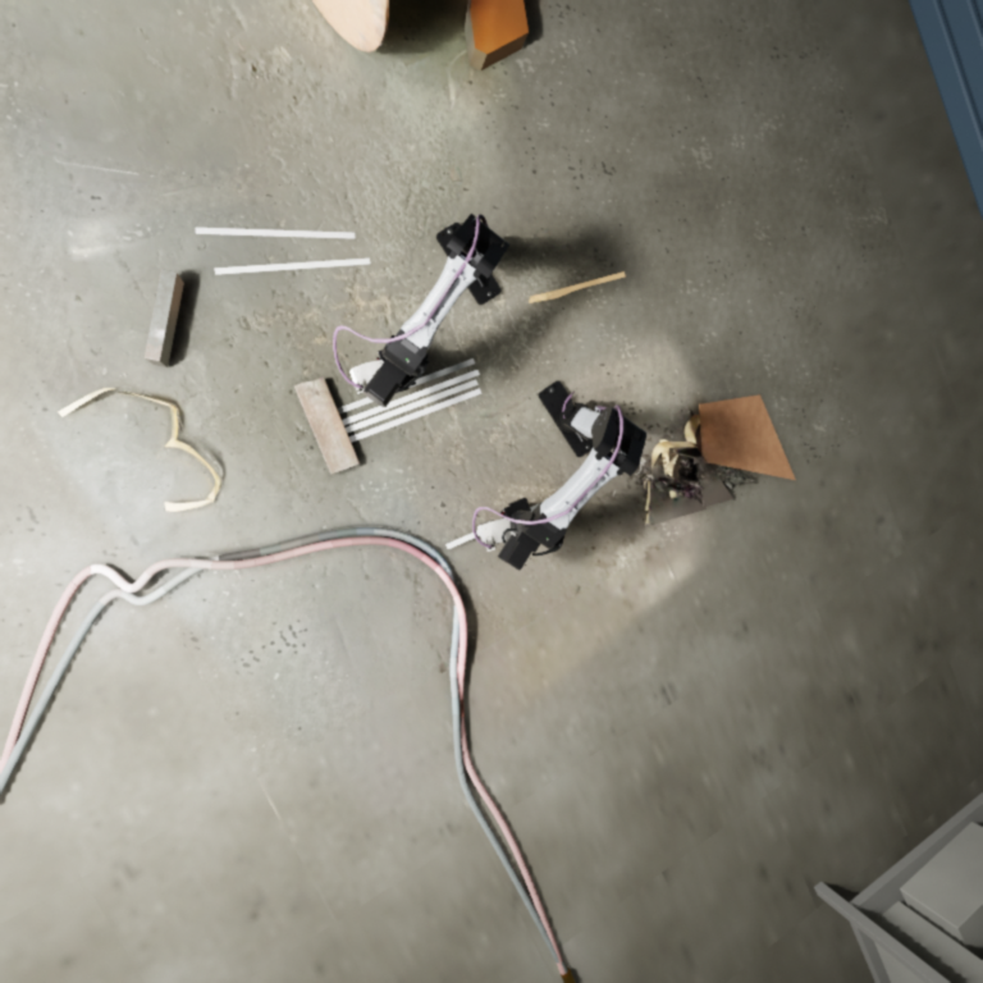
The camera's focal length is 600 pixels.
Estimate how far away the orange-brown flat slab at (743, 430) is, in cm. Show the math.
Actual size ≈ 20.9 cm
Edge pixels: (738, 398), (749, 470)
Size in pixels = √((749 − 738)² + (470 − 398)²) = 73 px
Distance from the camera = focal length × actual size ÷ size in pixels = 600 × 20.9 ÷ 73 = 171.8 cm
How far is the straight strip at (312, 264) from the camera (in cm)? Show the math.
Actual size ≈ 34.3 cm
Edge pixels: (215, 271), (369, 261)
Size in pixels = √((369 − 215)² + (271 − 261)²) = 154 px
Distance from the camera = focal length × actual size ÷ size in pixels = 600 × 34.3 ÷ 154 = 133.6 cm
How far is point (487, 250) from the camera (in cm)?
111.5
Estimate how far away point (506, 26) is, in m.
1.467
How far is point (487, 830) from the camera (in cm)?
149.8
